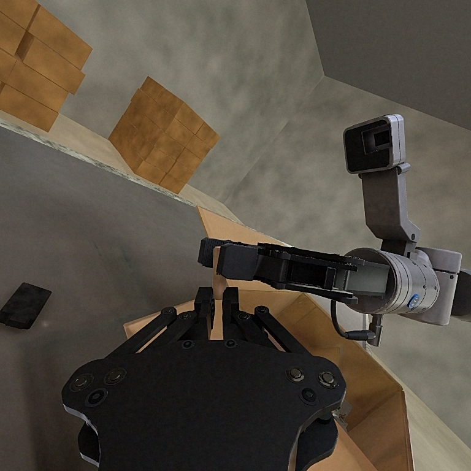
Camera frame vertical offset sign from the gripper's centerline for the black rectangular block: Down
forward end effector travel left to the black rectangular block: 5.5 centimeters
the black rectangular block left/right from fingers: 19.0 centimeters left
